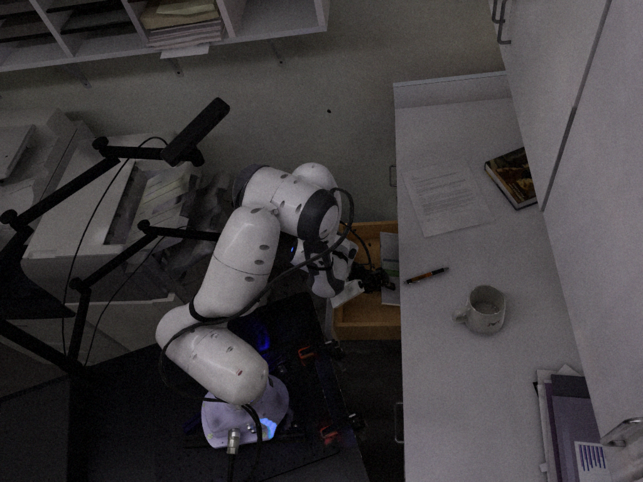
At what distance from the camera does the white mug near (477, 308) appear?
=> 127 cm
How far from the camera would you say the purple magazine near (549, 385) is?
=> 111 cm
how much further is the spot at (73, 307) than the spot at (29, 417) from the cam
=> 44 cm
How far does the spot at (148, 481) lie from the point of view of this shot?
=> 117 cm
Give me the depth of the spot at (416, 192).
=> 154 cm
Checking: how far is the white mug near (477, 308) from the purple magazine near (549, 385)?
=> 26 cm
What depth does the camera see the spot at (330, 89) at?
=> 177 cm
